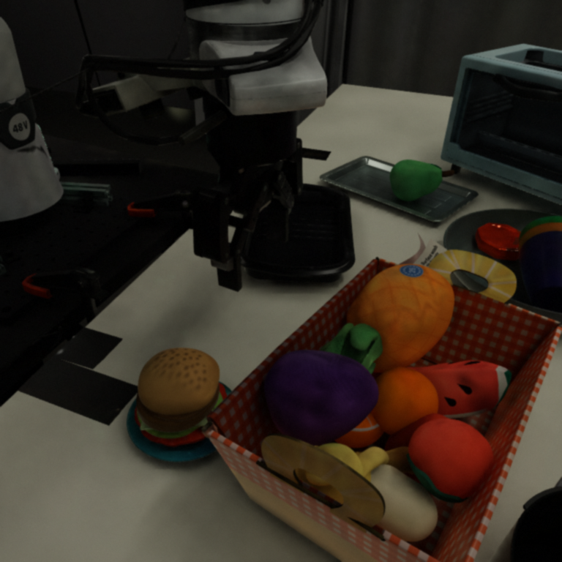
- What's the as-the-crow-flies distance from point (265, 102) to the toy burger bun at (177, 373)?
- about 22.5 cm
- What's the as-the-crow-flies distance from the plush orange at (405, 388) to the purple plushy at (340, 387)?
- about 8.0 cm
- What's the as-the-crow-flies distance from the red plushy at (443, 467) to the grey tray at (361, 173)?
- about 66.7 cm
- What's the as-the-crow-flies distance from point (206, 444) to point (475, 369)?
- about 23.3 cm
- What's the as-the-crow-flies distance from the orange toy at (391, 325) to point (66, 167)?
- about 69.0 cm
